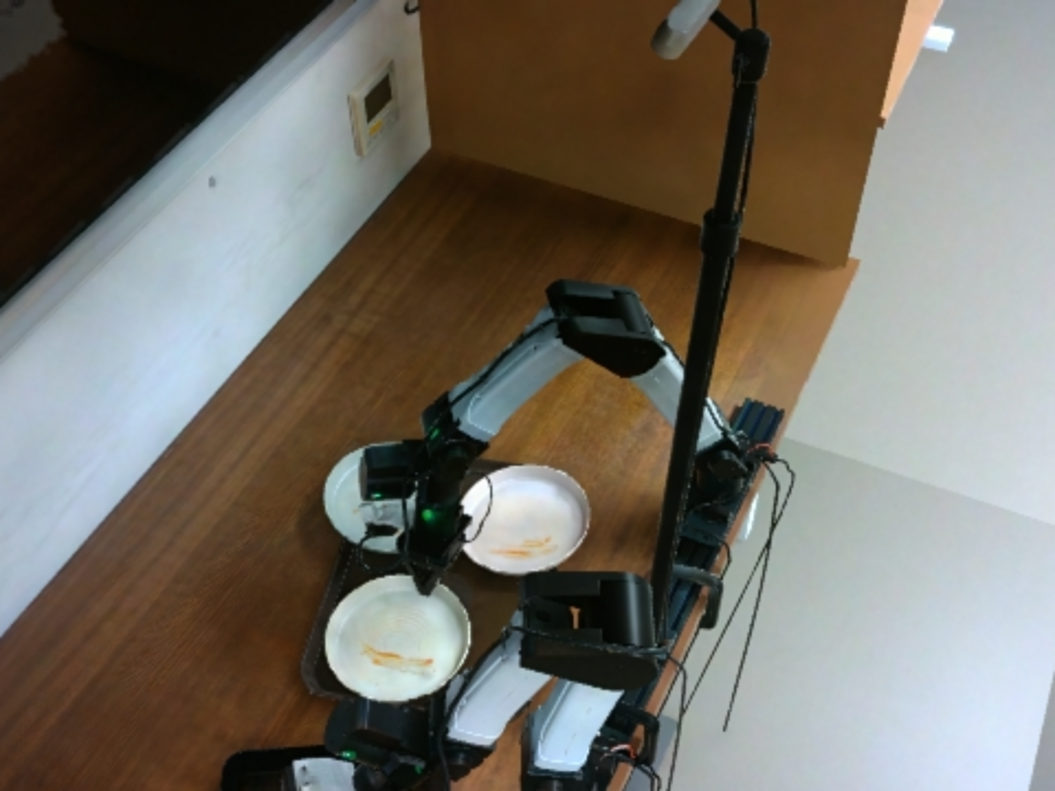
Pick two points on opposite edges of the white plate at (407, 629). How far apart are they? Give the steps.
Physical size ≈ 18.5 cm
Edges: (325, 639), (469, 639)
Apparent size = 469 − 325 = 144 px
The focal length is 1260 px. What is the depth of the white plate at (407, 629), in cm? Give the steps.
Depth = focal length × physical size ÷ apparent size = 1260 × 18.5 ÷ 144 = 161.9 cm
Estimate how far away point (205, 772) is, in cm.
151.7
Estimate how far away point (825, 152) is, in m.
1.951
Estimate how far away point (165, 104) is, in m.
1.666
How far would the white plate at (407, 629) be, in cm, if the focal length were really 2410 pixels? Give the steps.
Depth = focal length × physical size ÷ apparent size = 2410 × 18.5 ÷ 144 = 309.6 cm
